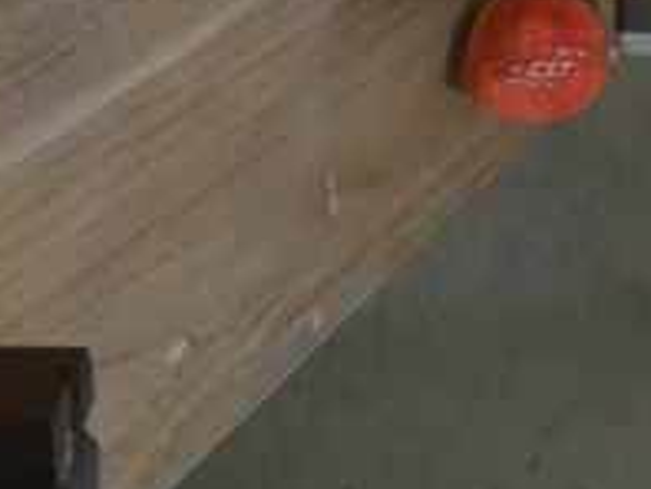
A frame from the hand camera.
Point (21, 110) lies at roughly 1.7 ft from the camera.
The distance between the camera and point (639, 345) comes out to 4.2 ft.
In this image, the depth of point (252, 487) is roughly 4.7 ft.
Out of point (351, 209) and point (543, 226), the one further from the camera is point (543, 226).
Point (626, 123) has a depth from the camera of 4.1 ft.
The direct distance between point (639, 345) and point (252, 487) works out to 0.9 ft.
